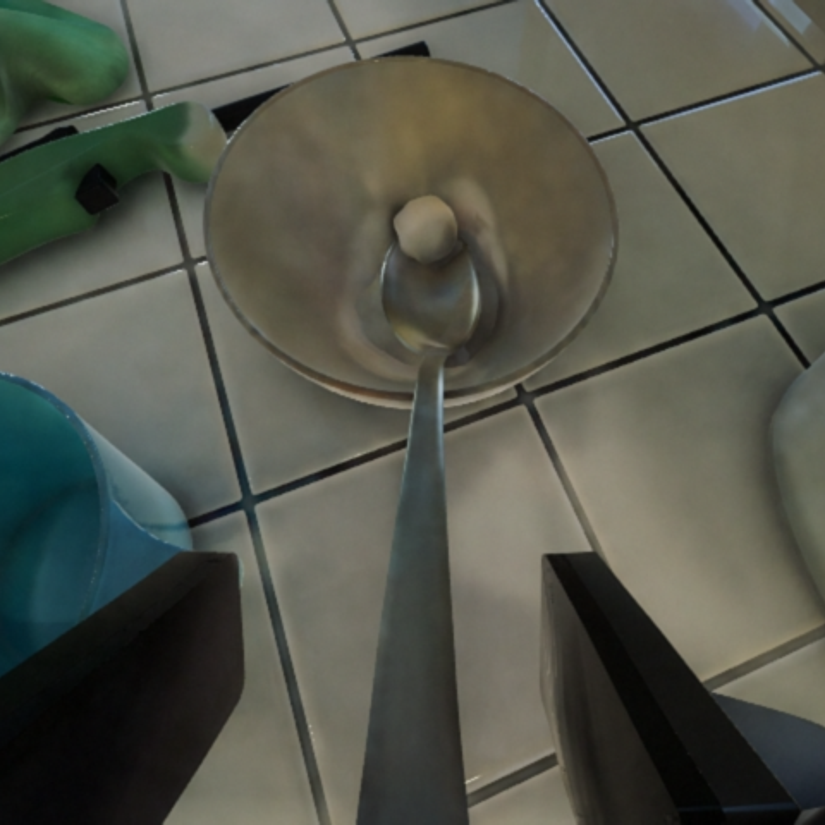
What's the move from fingertips to the green lighter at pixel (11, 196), per gripper axis in cm? Answer in JSON. Count right and down and forward as positive.
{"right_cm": -17.0, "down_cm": -10.3, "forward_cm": 13.4}

What's the move from fingertips to the spot at pixel (784, 425), per gripper axis in cm? Answer in JSON. Count right and down and forward as positive.
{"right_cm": 12.8, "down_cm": -1.4, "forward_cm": 9.7}

fingertips to the bowl located at (415, 167), forward component along the approach axis only in cm? Answer in JSON.
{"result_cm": 12.9}

How big is the gap between the gripper tips and the spot at pixel (403, 35) in cm? Answer in JSON.
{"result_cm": 30.0}

In the tool frame, what's the up-or-down component of the offset to the bowl located at (415, 167) from the tool axis in cm? Answer in JSON. Count down as positive.
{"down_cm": -11.3}

